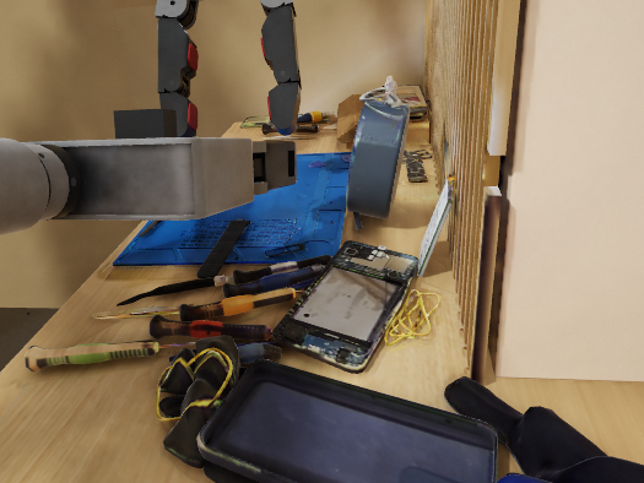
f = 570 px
camera range gap the opened phone at <371, 291> over the dark phone case at <336, 450>: 0.148 m
the blue alarm clock at <391, 120> z distance from camera: 0.539 m
viewer distance to the bunched black fabric at <217, 358>: 0.385 m
the tweezers at <103, 315> depth value: 0.473 m
Distance (the dark phone case at <336, 450>, the spot at <364, 126>): 0.313 m
the spot at <247, 14> camera range: 1.054 m
spatial distance the blue alarm clock at <391, 120> to the opened phone at <371, 291>: 0.170 m
